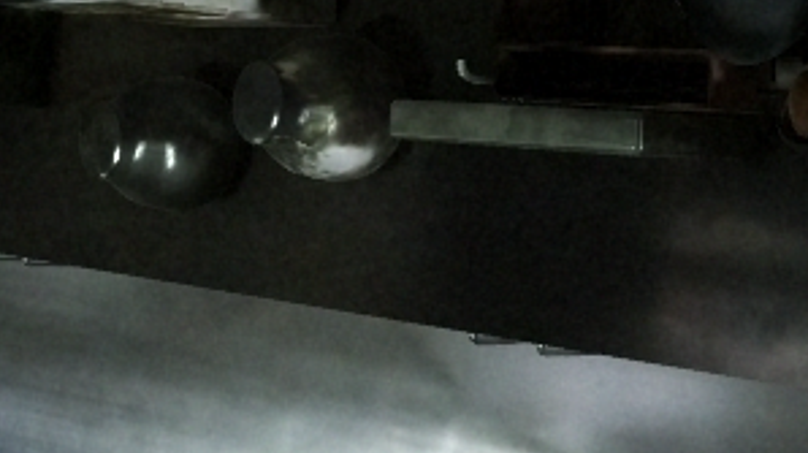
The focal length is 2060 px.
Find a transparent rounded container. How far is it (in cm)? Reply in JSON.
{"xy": [174, 134], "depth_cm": 185.0}
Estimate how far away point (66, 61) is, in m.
2.129
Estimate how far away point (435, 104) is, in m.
1.527
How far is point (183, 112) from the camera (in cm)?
185.8
